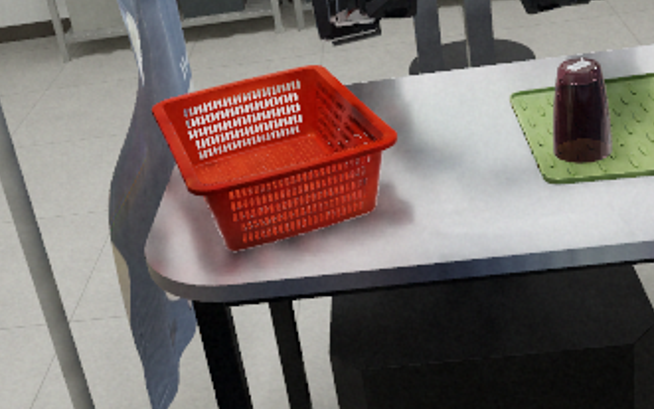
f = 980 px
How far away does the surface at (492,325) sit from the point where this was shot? 1.86 m
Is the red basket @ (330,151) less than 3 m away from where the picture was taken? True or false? true
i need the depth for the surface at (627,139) 1.34 m
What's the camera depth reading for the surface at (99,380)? 2.29 m
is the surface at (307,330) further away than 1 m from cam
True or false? true
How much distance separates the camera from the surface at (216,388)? 1.29 m
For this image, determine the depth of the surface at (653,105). 1.42 m
